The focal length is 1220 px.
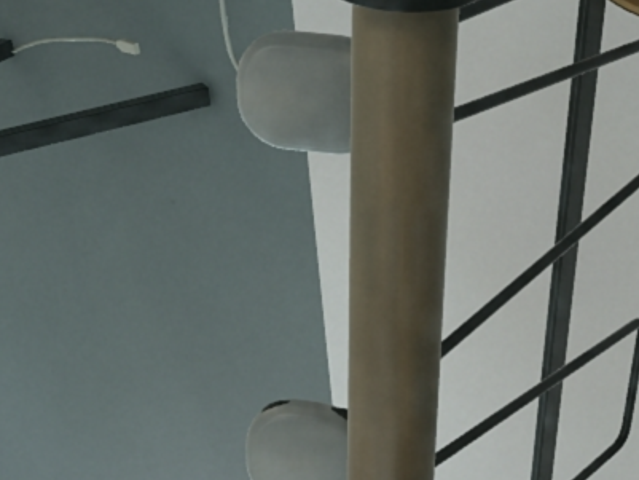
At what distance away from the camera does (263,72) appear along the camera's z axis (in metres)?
0.22

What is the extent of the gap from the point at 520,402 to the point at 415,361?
152 millimetres

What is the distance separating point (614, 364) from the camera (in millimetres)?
592

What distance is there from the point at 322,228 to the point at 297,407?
17.66 inches

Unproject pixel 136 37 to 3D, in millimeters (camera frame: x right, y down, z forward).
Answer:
(-295, -326, 1989)

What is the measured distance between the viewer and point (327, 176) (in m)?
0.69

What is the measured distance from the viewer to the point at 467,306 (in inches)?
25.52

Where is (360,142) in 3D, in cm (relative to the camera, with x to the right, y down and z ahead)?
(0.5, -1.2, 15.4)

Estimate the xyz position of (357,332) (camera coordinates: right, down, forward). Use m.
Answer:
(0.005, 0.013, 0.167)

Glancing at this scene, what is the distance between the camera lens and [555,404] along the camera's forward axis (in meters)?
0.39

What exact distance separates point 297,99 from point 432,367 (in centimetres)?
7.3

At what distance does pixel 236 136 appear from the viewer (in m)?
1.91

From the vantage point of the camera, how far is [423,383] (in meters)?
0.17

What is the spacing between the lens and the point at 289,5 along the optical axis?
5.620 ft

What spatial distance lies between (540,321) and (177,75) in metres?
1.41

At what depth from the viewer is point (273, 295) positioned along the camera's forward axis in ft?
6.57
